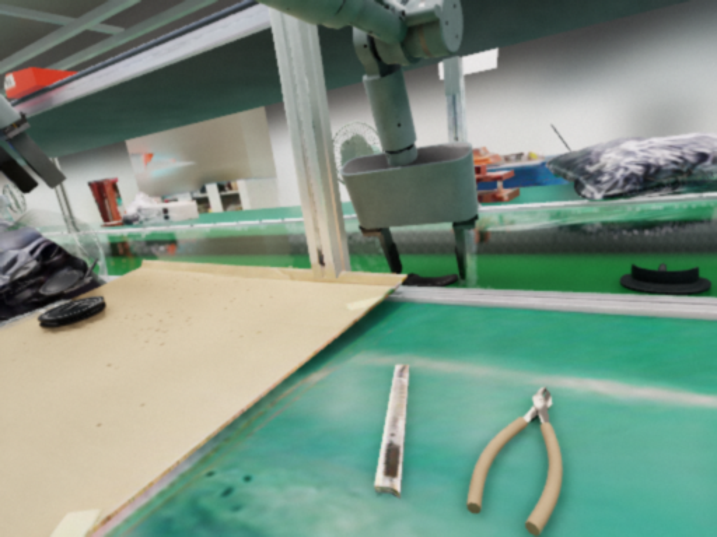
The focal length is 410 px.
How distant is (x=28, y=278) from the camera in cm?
68.9

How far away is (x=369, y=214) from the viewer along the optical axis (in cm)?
53.0

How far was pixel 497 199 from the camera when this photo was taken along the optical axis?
1.214 metres

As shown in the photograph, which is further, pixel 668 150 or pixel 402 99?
pixel 668 150

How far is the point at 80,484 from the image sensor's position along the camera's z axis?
262mm

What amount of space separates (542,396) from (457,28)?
0.320 m

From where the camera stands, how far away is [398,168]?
1.555 ft

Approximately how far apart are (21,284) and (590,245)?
3.042 feet

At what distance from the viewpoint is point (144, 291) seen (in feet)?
2.189

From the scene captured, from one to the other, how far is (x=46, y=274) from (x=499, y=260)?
0.767m

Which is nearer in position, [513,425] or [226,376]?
[513,425]

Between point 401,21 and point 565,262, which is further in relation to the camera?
point 565,262

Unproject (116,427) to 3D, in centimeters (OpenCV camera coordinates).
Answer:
(-18.6, 12.2, 31.8)

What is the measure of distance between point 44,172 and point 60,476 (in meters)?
0.580

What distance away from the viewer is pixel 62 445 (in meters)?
0.306

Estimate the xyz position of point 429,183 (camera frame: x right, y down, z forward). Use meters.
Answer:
(0.082, -0.098, 0.476)

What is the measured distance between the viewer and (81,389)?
390 mm
